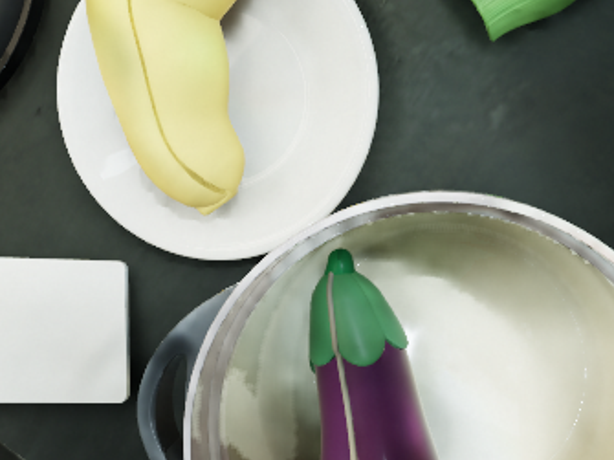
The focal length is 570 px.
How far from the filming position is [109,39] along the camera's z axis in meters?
0.152

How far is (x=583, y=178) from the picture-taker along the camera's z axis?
0.521 ft

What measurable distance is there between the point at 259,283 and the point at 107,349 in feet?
0.284

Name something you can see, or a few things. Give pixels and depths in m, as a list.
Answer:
- toy banana (156, 66): 0.151 m

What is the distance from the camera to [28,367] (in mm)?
208

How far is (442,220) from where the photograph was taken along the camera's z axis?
0.544 feet

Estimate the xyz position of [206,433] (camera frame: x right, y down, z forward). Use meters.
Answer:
(-0.023, 0.048, 0.143)

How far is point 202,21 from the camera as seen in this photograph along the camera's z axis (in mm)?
155

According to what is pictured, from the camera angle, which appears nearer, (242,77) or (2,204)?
(242,77)

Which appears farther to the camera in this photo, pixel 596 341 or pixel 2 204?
pixel 2 204

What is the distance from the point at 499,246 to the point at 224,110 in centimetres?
9.1

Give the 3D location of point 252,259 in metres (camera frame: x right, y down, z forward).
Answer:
(-0.017, 0.009, 0.190)

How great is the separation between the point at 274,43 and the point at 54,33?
7.7cm

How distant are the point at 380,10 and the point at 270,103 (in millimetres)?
45

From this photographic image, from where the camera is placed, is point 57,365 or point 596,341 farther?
point 57,365

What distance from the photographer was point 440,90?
0.167 metres

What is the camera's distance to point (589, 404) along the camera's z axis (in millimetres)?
163

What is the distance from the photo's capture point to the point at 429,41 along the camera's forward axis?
0.546ft
